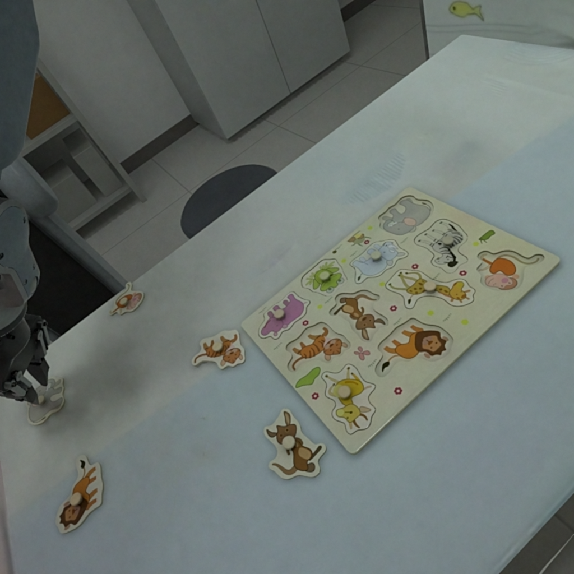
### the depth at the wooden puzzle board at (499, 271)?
0.467 m

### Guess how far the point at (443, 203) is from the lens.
0.554 m

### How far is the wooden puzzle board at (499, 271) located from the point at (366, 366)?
0.174 m

